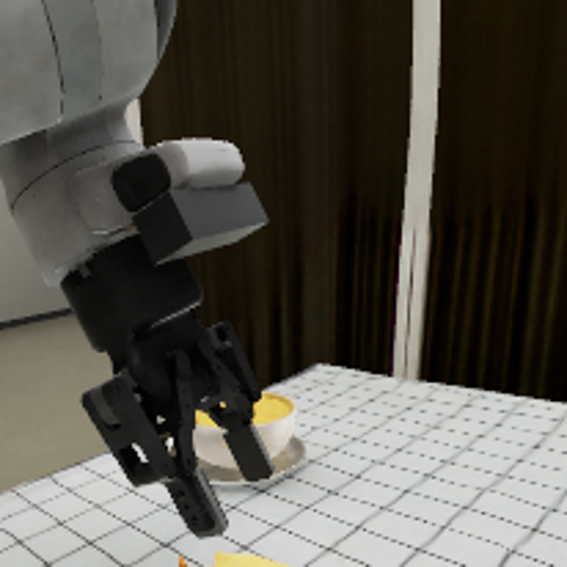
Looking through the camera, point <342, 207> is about 102 cm away.
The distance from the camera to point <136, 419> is 27 cm.
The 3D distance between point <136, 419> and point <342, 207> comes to 79 cm.
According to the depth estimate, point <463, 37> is 97 cm from the camera.
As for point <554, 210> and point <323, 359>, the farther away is point <323, 359>.
